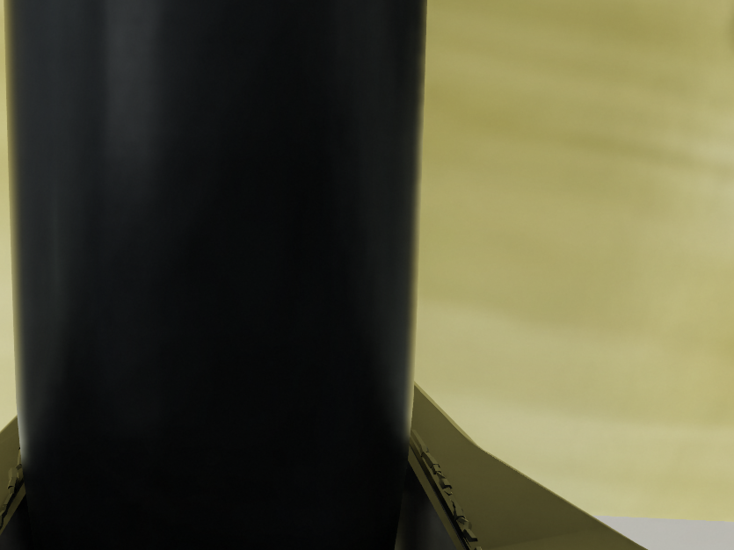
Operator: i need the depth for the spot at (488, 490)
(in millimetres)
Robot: 101 millimeters
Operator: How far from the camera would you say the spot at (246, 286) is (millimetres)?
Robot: 87 millimeters
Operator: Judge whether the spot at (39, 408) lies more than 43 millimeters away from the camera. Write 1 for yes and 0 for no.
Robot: 1
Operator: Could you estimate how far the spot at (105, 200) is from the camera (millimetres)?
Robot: 84 millimeters
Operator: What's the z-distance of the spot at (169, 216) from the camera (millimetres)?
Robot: 84 millimeters
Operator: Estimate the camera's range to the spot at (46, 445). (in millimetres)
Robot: 93 millimeters
